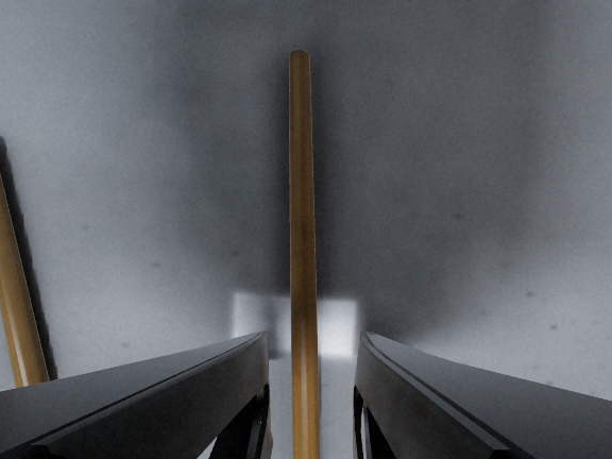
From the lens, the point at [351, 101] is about 74 millimeters away.
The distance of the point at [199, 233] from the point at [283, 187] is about 22 millimeters.
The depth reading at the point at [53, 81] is 77 millimeters.
